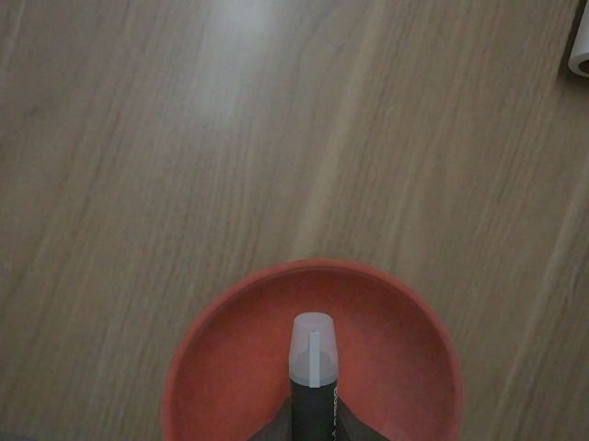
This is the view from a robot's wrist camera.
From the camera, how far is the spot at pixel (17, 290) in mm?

254 millimeters

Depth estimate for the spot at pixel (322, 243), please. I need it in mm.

273 millimeters

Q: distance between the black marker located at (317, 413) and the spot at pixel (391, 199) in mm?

153 millimeters

